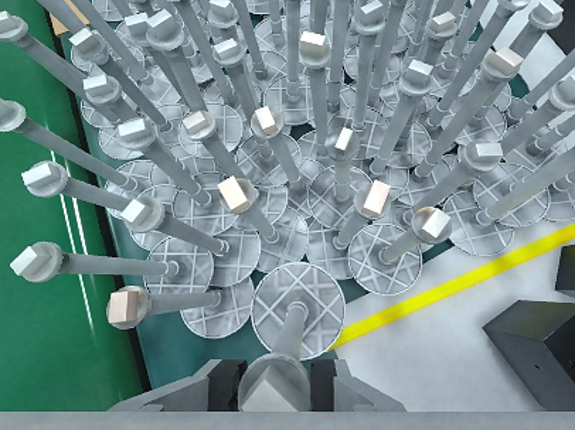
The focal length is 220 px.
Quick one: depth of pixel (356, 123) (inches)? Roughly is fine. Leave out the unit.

12

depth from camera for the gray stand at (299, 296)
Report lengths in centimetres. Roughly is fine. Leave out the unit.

22

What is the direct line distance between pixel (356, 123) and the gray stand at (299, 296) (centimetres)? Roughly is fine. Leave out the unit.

24

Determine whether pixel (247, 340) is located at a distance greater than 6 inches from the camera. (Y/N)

Y

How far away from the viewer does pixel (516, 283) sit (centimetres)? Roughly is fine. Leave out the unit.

23

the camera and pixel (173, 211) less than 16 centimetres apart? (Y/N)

N

